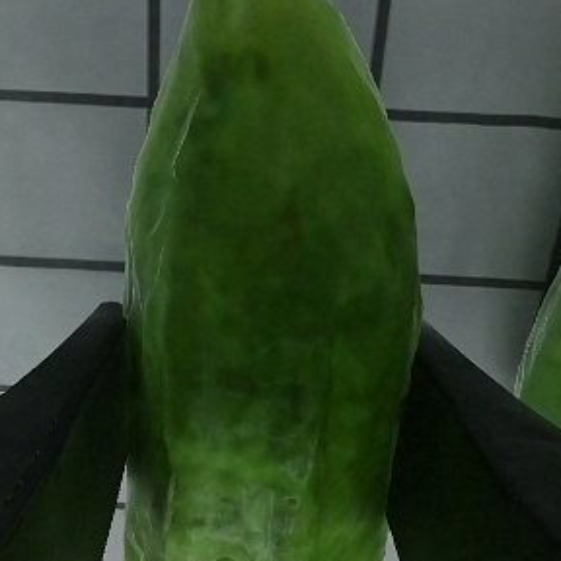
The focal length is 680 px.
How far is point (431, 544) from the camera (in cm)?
8.6
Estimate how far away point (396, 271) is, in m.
0.085
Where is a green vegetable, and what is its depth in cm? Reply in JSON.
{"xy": [217, 223], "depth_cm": 7.9}
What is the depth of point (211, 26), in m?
0.076
